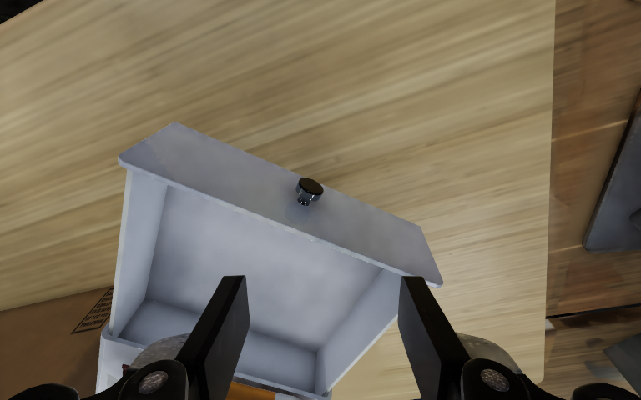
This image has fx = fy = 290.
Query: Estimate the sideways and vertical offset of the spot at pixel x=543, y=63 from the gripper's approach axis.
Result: Move the gripper 18.0 cm right and 10.0 cm up.
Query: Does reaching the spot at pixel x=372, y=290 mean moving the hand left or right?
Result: From what I can see, right.
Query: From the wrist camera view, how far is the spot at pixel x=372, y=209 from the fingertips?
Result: Around 8.3 cm to the spot at pixel x=372, y=209.
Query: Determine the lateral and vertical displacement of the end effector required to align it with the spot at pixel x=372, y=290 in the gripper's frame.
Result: It's 3.6 cm right and 5.8 cm down.
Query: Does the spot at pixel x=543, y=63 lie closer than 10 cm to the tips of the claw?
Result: no
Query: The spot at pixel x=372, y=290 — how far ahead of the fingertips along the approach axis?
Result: I'd say 8.6 cm.
